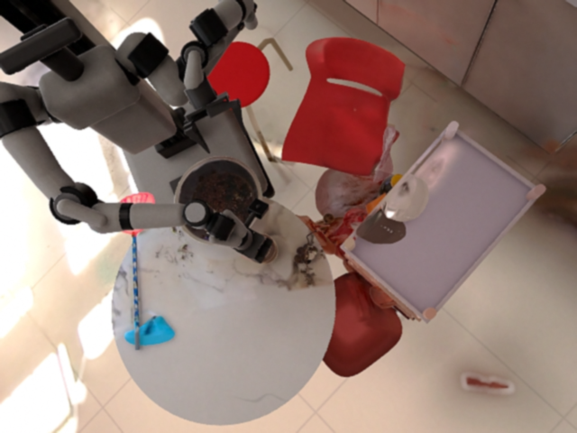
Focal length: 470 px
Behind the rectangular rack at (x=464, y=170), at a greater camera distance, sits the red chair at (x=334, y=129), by 53.0 cm.
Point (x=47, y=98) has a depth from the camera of 108.4 cm.
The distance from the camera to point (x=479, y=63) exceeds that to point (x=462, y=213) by 40.0 cm.
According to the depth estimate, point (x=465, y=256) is 113.6 cm from the camera.
